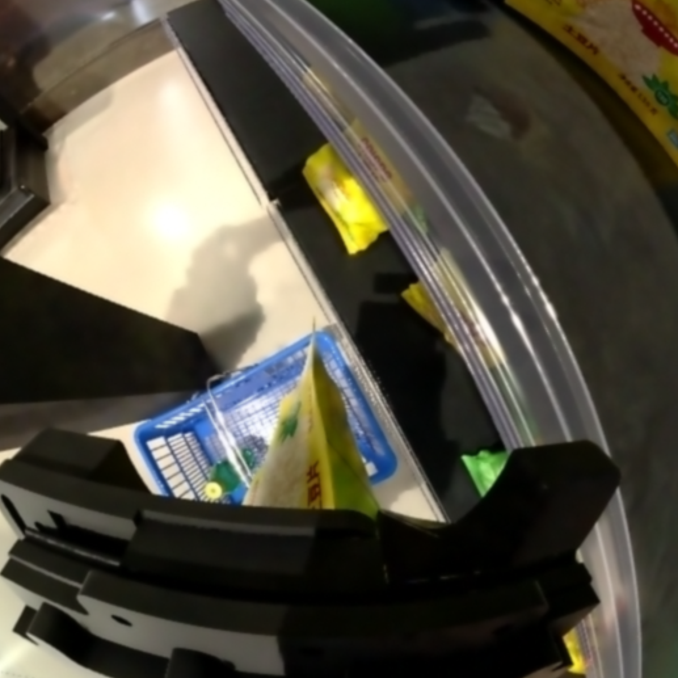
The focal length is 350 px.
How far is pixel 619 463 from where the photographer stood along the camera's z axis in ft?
0.46

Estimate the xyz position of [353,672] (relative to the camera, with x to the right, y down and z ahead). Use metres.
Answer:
(0.002, 0.035, 0.026)

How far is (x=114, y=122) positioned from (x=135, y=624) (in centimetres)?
128.9

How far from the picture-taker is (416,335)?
1.914 ft

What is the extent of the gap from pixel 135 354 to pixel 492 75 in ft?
1.58

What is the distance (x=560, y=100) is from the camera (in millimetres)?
164

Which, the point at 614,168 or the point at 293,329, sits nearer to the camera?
the point at 614,168

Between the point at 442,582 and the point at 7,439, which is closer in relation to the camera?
the point at 442,582

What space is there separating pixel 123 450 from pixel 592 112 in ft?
0.99

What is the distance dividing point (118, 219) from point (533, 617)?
1044 mm

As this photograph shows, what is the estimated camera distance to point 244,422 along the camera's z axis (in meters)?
0.75

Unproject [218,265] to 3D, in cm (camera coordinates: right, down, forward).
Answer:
(-28.4, -17.4, 78.7)

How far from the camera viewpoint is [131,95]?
2.747ft

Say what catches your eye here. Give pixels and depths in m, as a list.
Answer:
- blue shopping basket (144,436): 0.569 m

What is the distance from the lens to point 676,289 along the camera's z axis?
154 millimetres

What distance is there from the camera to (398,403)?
57.0 centimetres

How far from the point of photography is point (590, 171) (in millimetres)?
158

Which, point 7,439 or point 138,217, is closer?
point 7,439
